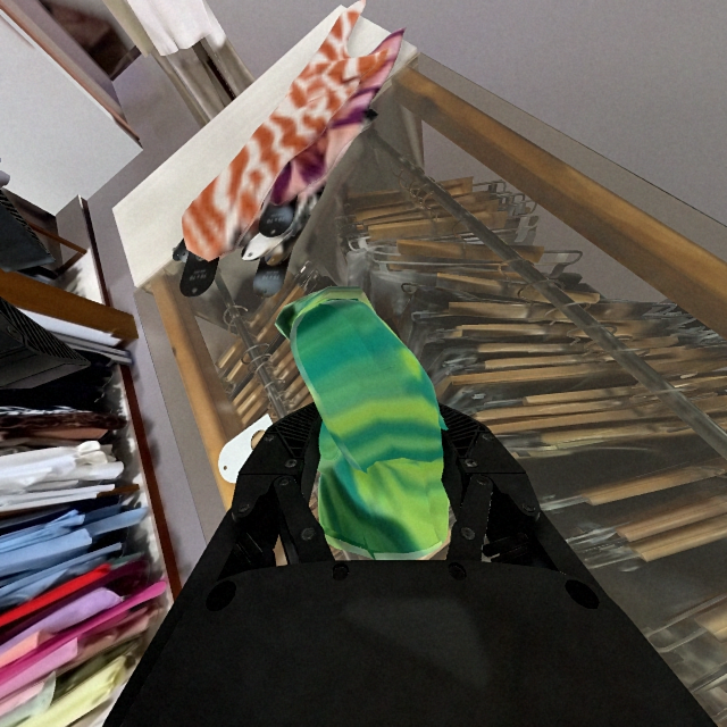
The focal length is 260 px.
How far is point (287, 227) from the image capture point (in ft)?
1.11

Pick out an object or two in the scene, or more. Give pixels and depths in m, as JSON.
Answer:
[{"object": "green patterned scarf", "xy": [342, 369], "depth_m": 0.129}, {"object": "purple scarf", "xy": [356, 109], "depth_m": 0.373}]

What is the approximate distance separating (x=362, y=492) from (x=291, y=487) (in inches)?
2.24

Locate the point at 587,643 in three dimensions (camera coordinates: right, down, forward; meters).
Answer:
(0.037, 0.046, 0.042)

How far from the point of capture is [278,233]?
0.34 metres

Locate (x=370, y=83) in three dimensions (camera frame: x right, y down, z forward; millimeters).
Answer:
(11, -425, 388)

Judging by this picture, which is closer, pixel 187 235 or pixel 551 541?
pixel 551 541

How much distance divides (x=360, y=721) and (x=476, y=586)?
1.09 inches

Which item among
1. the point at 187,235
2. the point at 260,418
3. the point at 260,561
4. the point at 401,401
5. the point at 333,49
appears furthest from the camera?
the point at 333,49

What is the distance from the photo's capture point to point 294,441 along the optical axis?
0.12 m

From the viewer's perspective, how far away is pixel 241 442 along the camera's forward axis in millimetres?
313

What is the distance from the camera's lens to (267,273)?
0.36 metres

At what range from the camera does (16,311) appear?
110mm

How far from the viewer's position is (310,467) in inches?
4.86

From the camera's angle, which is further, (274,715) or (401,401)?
(401,401)

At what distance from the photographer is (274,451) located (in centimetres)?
11.5

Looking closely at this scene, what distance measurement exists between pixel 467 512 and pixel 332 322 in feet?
0.30

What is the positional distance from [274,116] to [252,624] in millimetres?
568
